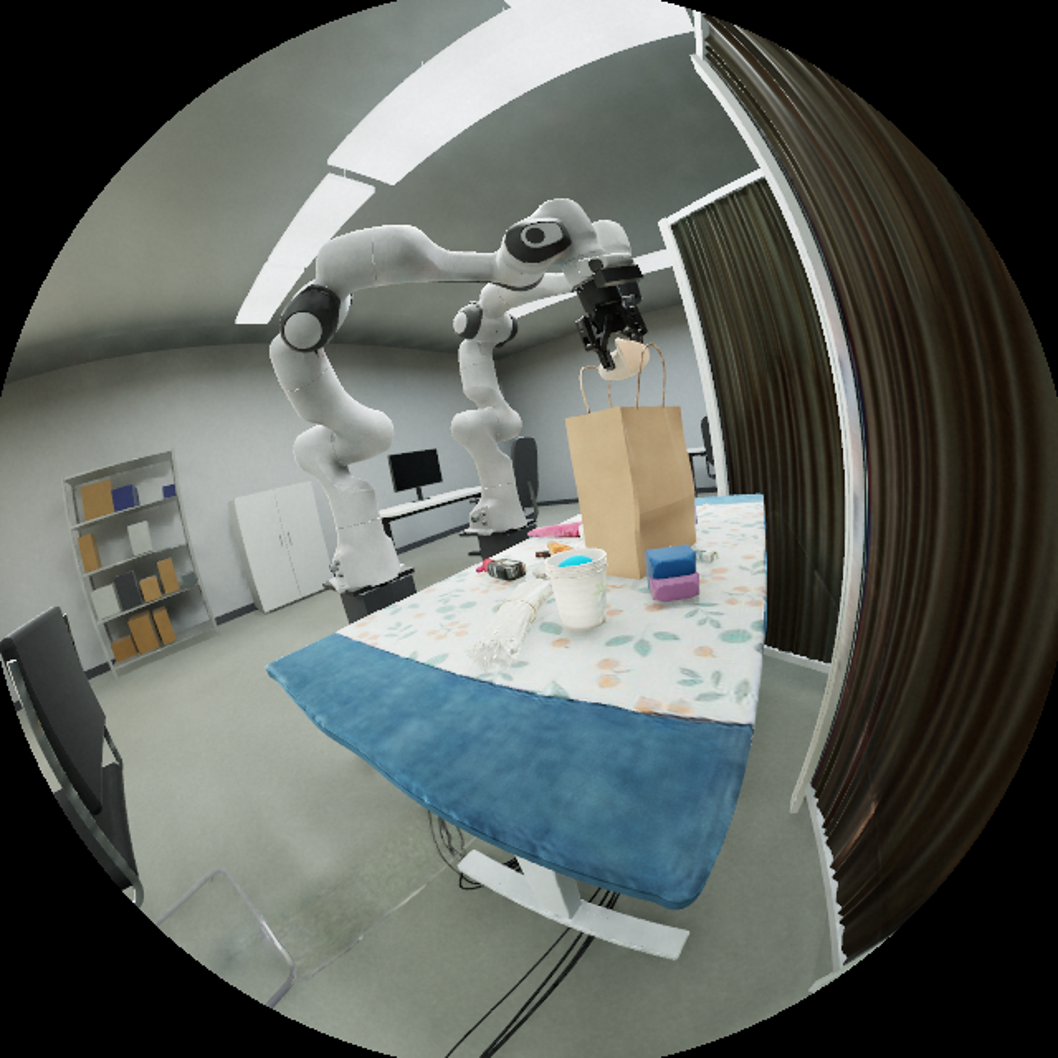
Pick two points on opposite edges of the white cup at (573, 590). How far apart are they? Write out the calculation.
Physical span ~ 6.2 cm
Edge pixels: (554, 594), (606, 585)
Span in pixels = sqrt((606 - 554)**2 + (594 - 585)**2) = 53 px
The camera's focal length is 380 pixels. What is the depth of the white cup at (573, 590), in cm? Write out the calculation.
Depth = focal length * physical span / span in pixels = 380 * 6.2 / 53 = 44.5 cm
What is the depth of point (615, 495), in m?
0.57
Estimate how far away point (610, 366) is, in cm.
59.9
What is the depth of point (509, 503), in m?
1.16
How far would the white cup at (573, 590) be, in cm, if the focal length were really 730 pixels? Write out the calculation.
Depth = focal length * physical span / span in pixels = 730 * 6.2 / 53 = 85.4 cm
